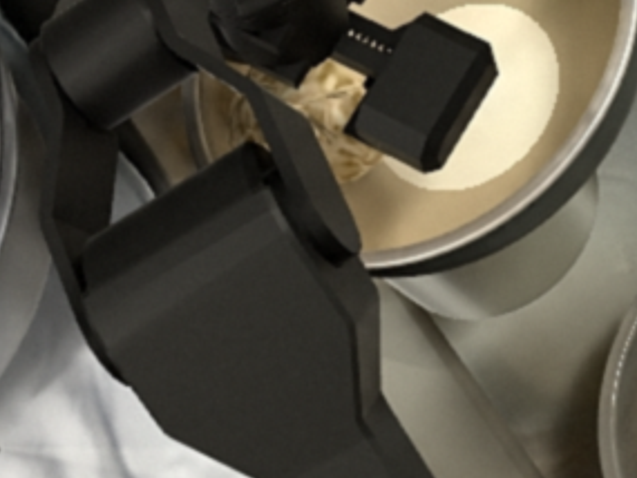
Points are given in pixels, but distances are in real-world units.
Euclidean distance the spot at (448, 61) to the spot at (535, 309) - 31.9 cm
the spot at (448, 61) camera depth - 104.7 cm
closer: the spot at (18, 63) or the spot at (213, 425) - the spot at (213, 425)
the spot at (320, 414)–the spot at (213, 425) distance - 3.2 cm
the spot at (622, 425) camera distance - 121.3 cm
